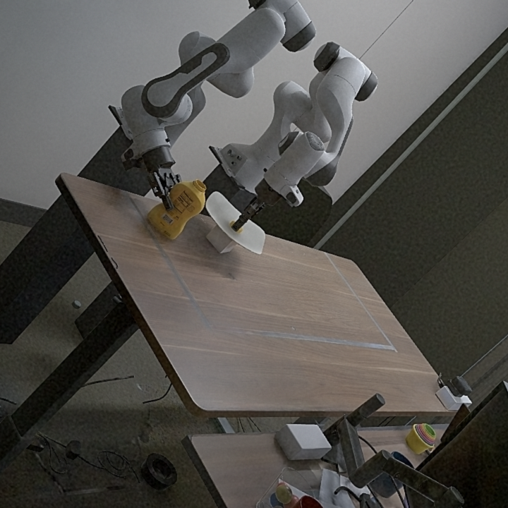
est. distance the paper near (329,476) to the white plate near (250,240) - 0.75m
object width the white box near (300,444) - 0.08m
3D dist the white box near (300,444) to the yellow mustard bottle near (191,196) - 0.70m
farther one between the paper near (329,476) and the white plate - The white plate
